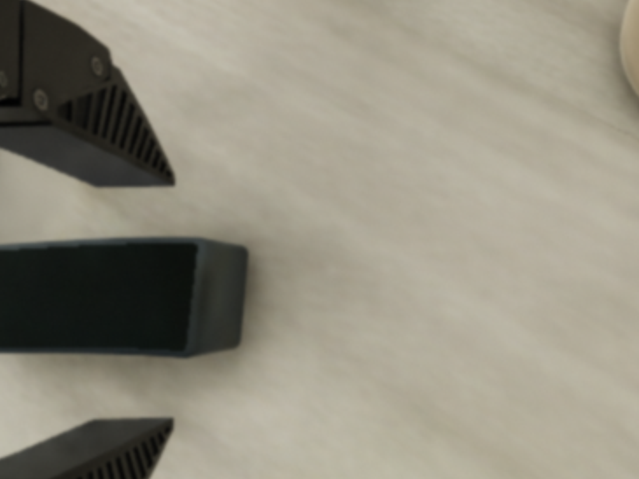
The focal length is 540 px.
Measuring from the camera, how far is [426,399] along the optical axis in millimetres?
189

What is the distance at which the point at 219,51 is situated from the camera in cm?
23.8

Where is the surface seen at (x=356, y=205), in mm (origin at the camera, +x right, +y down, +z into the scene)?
(15, -13, 207)

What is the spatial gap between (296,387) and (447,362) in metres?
0.060

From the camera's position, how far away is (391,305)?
0.198 meters

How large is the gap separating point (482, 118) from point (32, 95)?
5.32 inches

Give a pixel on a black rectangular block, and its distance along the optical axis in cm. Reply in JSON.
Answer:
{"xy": [35, 278], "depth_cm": 22.0}

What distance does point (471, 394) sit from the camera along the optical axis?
7.19 inches

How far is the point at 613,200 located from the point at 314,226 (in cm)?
11.0

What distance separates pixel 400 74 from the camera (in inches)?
8.09

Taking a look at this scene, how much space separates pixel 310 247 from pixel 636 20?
0.133 meters

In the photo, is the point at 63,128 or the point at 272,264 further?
the point at 272,264

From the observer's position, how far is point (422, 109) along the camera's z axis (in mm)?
200

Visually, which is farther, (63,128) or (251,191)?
(251,191)

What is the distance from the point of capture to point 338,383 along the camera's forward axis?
0.203 m

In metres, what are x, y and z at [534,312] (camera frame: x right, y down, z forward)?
(0.075, 0.025, 0.177)

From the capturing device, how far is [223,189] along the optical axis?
0.231m

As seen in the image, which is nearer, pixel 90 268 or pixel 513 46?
pixel 513 46
